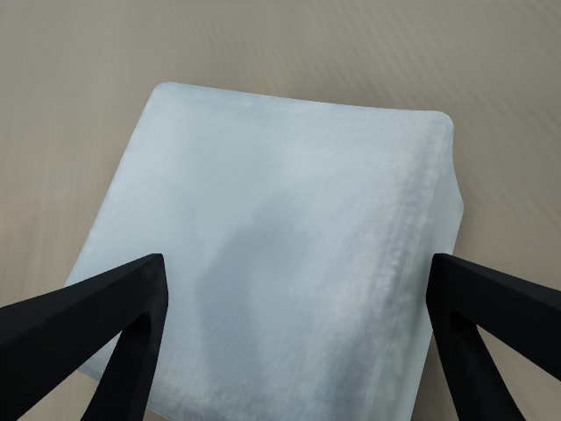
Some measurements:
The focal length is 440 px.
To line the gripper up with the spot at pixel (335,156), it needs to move 10 millimetres to the right.
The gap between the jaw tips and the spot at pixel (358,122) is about 42 millimetres.
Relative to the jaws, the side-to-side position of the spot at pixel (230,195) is 18 millimetres to the left.
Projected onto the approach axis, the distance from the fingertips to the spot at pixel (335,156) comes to 16 millimetres.
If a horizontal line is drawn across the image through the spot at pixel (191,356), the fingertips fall above it.
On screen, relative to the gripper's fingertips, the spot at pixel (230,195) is higher.
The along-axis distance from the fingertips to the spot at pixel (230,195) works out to 22 millimetres.
